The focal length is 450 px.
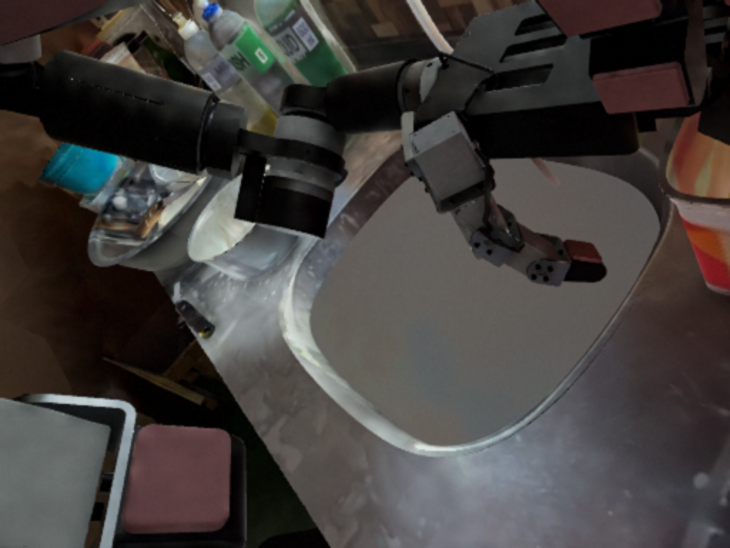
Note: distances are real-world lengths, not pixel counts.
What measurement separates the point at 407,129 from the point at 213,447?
23.2 cm

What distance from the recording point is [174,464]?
97 mm

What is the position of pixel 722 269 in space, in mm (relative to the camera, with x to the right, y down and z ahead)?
(213, -3, 271)

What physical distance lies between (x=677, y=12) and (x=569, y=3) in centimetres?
3.2

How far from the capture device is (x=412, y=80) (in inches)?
13.01

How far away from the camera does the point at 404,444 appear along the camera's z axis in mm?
369

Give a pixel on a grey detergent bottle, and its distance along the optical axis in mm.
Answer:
(257, 66), 659 mm

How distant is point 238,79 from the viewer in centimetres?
73.9

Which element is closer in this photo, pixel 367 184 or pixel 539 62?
pixel 539 62

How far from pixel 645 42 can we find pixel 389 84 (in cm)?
23.1

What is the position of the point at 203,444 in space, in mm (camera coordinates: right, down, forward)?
(-37, 39, 103)

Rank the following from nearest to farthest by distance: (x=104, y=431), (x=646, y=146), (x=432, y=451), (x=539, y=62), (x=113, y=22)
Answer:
(x=104, y=431), (x=539, y=62), (x=432, y=451), (x=646, y=146), (x=113, y=22)

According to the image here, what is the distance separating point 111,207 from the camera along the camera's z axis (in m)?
0.896

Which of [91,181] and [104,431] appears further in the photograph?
[91,181]

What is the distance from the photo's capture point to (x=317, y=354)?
529 millimetres

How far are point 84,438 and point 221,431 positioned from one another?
0.092 feet

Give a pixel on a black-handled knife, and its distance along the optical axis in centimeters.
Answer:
(191, 314), 65.3 centimeters

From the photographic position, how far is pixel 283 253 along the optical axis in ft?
2.017

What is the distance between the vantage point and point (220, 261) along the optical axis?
0.594m

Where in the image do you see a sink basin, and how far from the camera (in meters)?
[365,413], 0.414 meters
